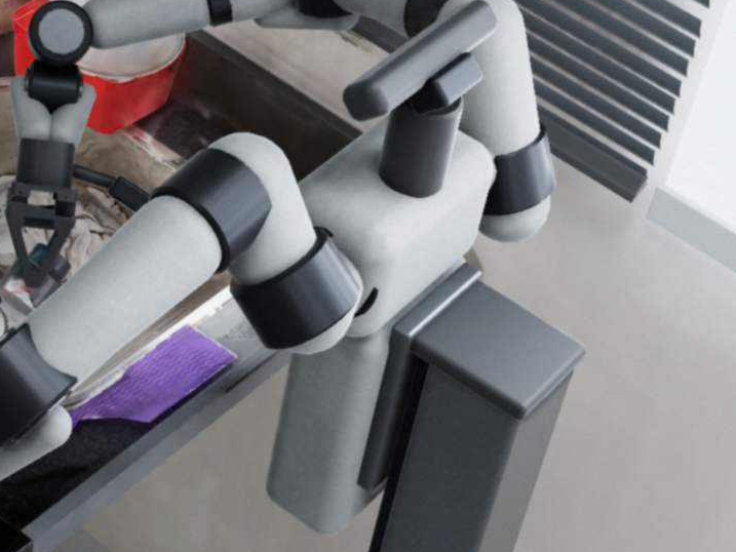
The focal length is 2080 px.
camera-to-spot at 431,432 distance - 6ft
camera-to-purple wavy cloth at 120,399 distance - 7ft
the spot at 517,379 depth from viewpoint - 6ft
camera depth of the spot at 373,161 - 6ft
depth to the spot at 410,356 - 6ft
